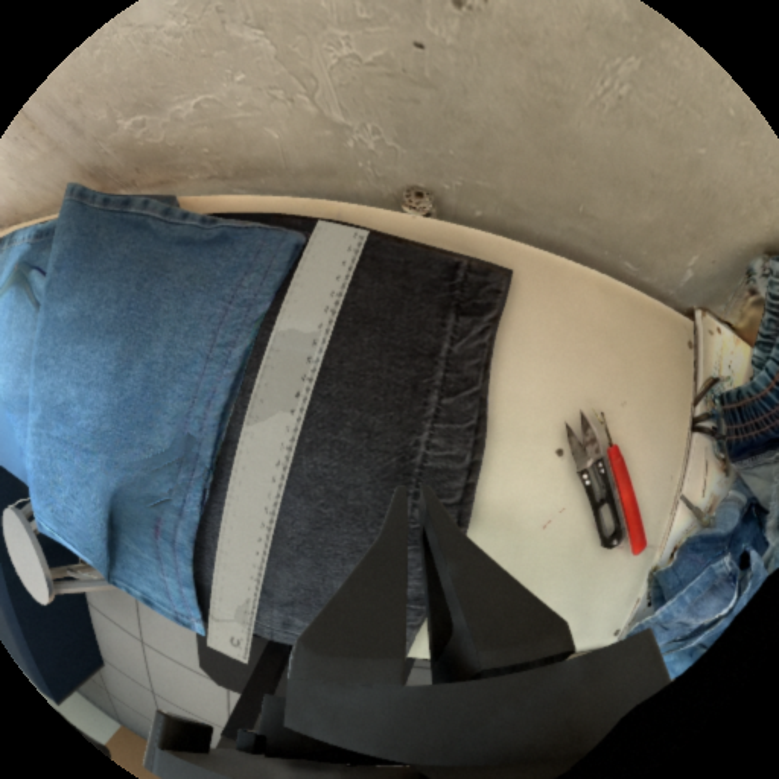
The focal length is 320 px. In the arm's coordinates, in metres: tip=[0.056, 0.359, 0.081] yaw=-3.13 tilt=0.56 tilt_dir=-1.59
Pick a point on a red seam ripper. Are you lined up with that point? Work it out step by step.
Red seam ripper: at (616, 466)
Spot straight below the gripper: (403, 470)
Error right in the image ≈ 0.140 m
Error up in the image ≈ -0.007 m
Image right, in the arm's axes = (cos(yaw), sin(yaw)) = (cos(-3.13), sin(-3.13)) = (-1.000, -0.012)
Image up, in the arm's axes = (-sin(yaw), cos(yaw)) = (0.012, -1.000)
Move = error right * image right + error up * image up = 0.140 * (-1.000, -0.012) + (-0.007) * (0.012, -1.000) = (-0.140, 0.005) m
Goal = tip + move = (0.056, 0.359) + (-0.140, 0.005) = (-0.084, 0.364) m
Distance to move = sqrt((-0.140)^2 + 0.005^2) = 0.140 m
Lined up (within 0.02 m)? 0.140 >= 0.02, so no
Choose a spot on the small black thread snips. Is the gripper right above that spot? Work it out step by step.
Small black thread snips: at (577, 451)
Spot straight below the gripper: (403, 470)
Error right in the image ≈ 0.109 m
Error up in the image ≈ 0.006 m
Image right, in the arm's axes = (cos(yaw), sin(yaw)) = (cos(-3.13), sin(-3.13)) = (-1.000, -0.012)
Image up, in the arm's axes = (-sin(yaw), cos(yaw)) = (0.012, -1.000)
Move = error right * image right + error up * image up = 0.109 * (-1.000, -0.012) + 0.006 * (0.012, -1.000) = (-0.109, -0.007) m
Goal = tip + move = (0.056, 0.359) + (-0.109, -0.007) = (-0.053, 0.352) m
Distance to move = sqrt((-0.109)^2 + (-0.007)^2) = 0.109 m
Lined up (within 0.02 m)? 0.109 >= 0.02, so no
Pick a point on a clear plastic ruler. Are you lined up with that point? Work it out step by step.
Clear plastic ruler: at (300, 330)
Spot straight below the gripper: (403, 470)
Error right in the image ≈ -0.057 m
Error up in the image ≈ 0.077 m
Image right, in the arm's axes = (cos(yaw), sin(yaw)) = (cos(-3.13), sin(-3.13)) = (-1.000, -0.012)
Image up, in the arm's axes = (-sin(yaw), cos(yaw)) = (0.012, -1.000)
Move = error right * image right + error up * image up = -0.057 * (-1.000, -0.012) + 0.077 * (0.012, -1.000) = (0.058, -0.076) m
Goal = tip + move = (0.056, 0.359) + (0.058, -0.076) = (0.114, 0.283) m
Distance to move = sqrt(0.058^2 + (-0.076)^2) = 0.096 m
Lined up (within 0.02 m)? 0.096 >= 0.02, so no
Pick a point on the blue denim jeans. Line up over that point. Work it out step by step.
Blue denim jeans: at (104, 288)
Spot straight below the gripper: (403, 470)
Error right in the image ≈ -0.204 m
Error up in the image ≈ 0.113 m
Image right, in the arm's axes = (cos(yaw), sin(yaw)) = (cos(-3.13), sin(-3.13)) = (-1.000, -0.012)
Image up, in the arm's axes = (-sin(yaw), cos(yaw)) = (0.012, -1.000)
Move = error right * image right + error up * image up = -0.204 * (-1.000, -0.012) + 0.113 * (0.012, -1.000) = (0.205, -0.111) m
Goal = tip + move = (0.056, 0.359) + (0.205, -0.111) = (0.261, 0.248) m
Distance to move = sqrt(0.205^2 + (-0.111)^2) = 0.233 m
Already lined up (within 0.02 m)? 0.233 >= 0.02, so no
